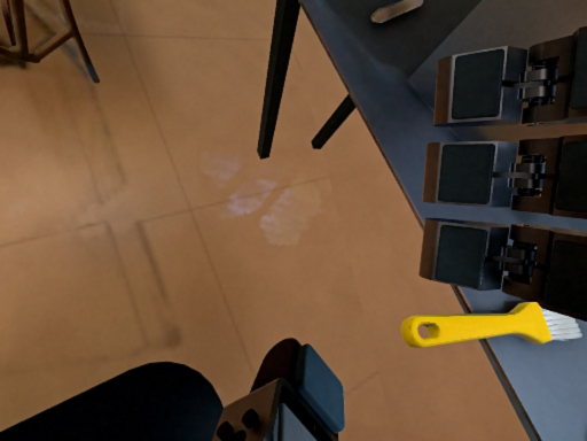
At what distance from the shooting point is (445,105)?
12.8 cm

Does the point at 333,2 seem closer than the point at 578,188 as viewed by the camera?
No

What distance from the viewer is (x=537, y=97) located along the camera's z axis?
118 millimetres

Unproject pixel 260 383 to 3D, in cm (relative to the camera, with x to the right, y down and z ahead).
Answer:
(-1.0, 5.0, 10.3)

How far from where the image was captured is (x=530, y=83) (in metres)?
0.12

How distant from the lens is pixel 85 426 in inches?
13.85

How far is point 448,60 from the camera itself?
0.413 feet

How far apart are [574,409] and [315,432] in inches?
7.64

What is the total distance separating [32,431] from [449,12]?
23.14 inches

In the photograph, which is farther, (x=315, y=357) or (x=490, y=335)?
(x=490, y=335)

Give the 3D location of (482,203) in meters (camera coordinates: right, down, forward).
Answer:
(0.070, -0.006, 0.126)

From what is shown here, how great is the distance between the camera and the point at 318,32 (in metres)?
0.23

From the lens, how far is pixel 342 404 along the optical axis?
0.10m

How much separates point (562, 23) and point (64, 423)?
0.52m

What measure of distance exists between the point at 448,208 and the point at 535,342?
0.09 m

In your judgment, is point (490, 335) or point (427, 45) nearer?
point (490, 335)

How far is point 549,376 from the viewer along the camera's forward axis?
7.80 inches
